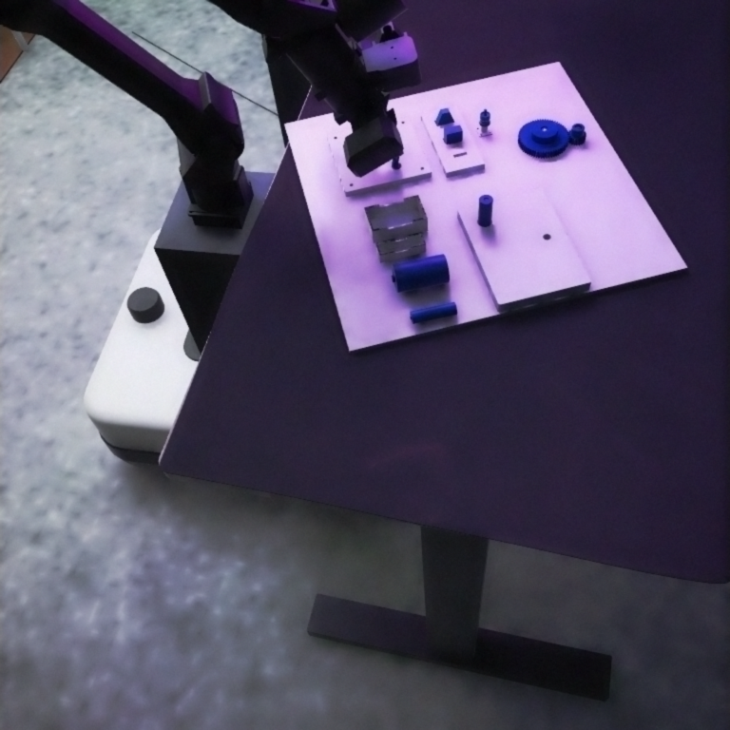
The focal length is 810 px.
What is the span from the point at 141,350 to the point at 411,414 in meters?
0.902

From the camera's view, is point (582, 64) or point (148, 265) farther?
point (148, 265)

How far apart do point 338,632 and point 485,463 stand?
76.4 cm

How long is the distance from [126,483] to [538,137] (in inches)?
43.34

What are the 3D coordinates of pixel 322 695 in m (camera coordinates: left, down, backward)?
(0.073, 0.572, -1.405)

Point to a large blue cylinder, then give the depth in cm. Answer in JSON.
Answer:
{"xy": [411, 269], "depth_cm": 88.1}

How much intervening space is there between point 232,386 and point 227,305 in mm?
111

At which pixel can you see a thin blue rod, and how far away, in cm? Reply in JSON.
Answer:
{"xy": [433, 312], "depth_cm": 87.0}

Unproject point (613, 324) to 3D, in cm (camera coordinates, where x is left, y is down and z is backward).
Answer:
(-26.6, -4.3, -86.7)

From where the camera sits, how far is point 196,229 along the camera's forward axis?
0.997m

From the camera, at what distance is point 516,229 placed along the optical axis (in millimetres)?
925

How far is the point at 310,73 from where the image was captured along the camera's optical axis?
0.853m

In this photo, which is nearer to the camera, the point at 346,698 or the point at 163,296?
the point at 346,698

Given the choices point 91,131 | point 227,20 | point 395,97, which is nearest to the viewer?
point 395,97

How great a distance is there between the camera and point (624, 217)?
941mm

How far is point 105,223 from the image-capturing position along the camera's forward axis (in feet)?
6.845

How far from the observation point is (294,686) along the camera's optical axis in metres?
1.417

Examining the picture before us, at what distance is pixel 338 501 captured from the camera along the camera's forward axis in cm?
77.9

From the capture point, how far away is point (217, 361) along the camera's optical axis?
881 millimetres
